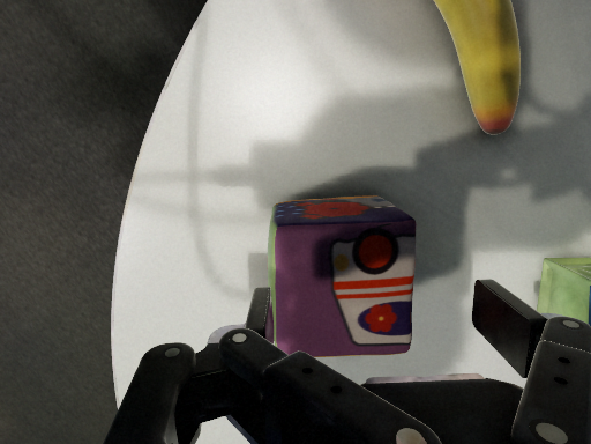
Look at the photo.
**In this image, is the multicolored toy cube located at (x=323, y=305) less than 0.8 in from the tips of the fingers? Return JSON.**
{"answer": false}

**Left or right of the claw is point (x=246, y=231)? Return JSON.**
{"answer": "left"}

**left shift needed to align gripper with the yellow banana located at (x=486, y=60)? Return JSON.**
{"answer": false}

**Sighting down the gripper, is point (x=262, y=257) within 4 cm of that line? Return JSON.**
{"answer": false}

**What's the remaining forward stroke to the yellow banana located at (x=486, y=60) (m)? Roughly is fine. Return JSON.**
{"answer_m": 0.07}

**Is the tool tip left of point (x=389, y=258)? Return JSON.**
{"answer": true}

